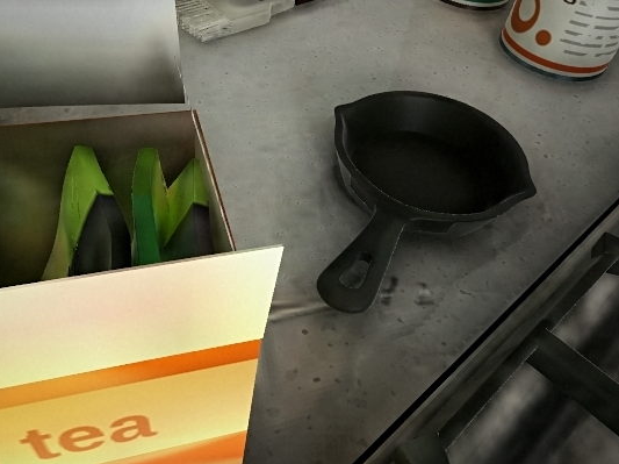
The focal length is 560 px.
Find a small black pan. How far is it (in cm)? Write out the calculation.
Pixel: (397, 145)
Edge pixels: (340, 104), (431, 238)
Span in the image = √((431 − 340)² + (238 − 104)²) = 162 px
Physical span ≈ 8.2 cm
Distance = focal length × physical span / span in the image = 560 × 8.2 / 162 = 28.3 cm
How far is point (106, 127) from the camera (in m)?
0.135
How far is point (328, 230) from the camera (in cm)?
25.6
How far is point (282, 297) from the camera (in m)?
0.230
